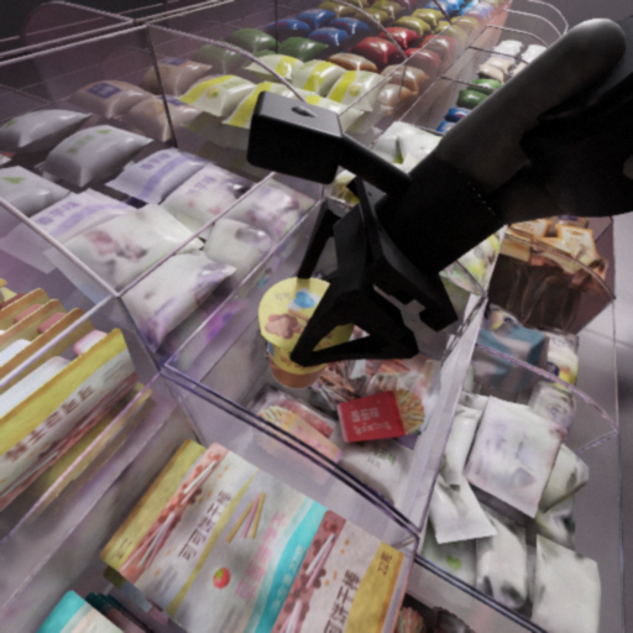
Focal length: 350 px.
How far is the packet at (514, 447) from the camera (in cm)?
49.5
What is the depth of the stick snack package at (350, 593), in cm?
27.1
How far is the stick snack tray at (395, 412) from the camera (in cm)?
45.6
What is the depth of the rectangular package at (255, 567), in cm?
28.9
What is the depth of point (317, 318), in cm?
19.8
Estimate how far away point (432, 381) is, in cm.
49.5
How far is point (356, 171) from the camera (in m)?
0.177
